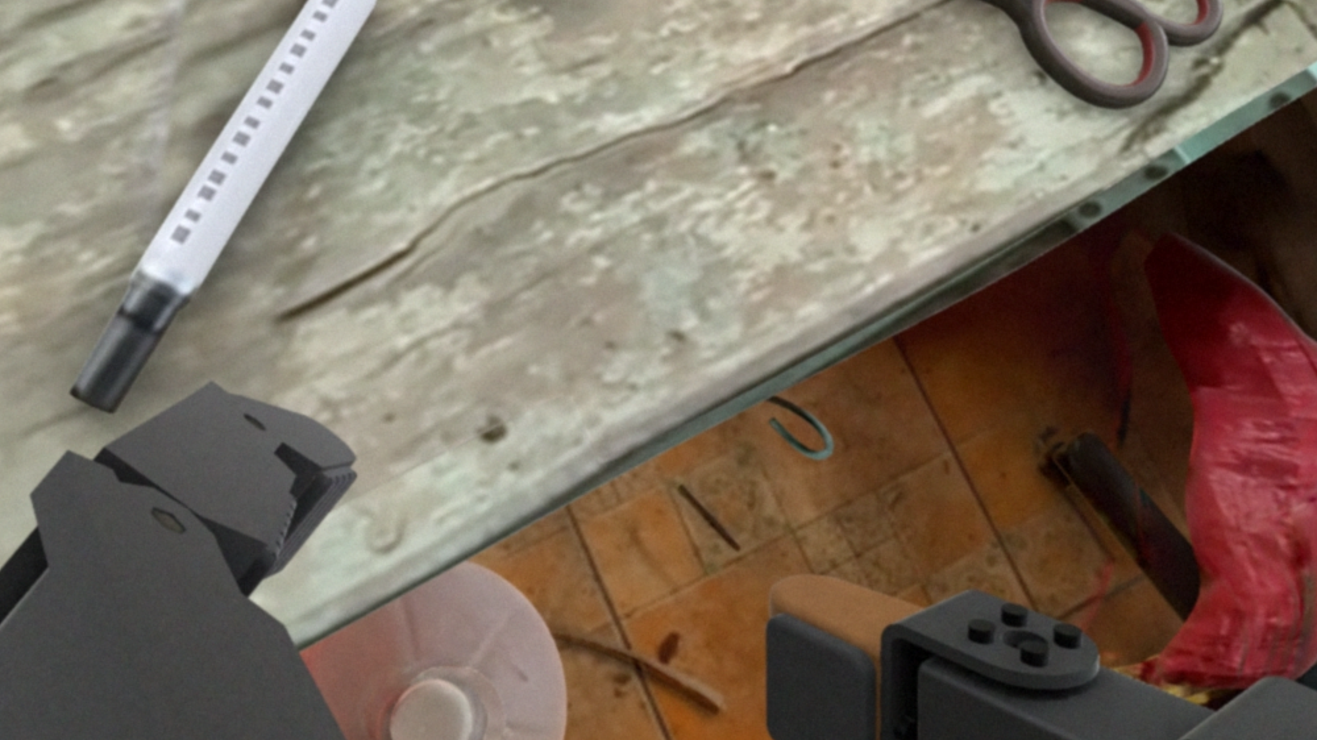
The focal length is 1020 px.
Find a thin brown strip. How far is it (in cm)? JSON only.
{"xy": [669, 681], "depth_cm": 95.2}
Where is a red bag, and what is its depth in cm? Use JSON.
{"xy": [1258, 499], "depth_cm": 87.8}
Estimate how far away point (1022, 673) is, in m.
0.137
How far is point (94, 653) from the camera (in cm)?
7.6
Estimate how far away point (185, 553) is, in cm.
9.4
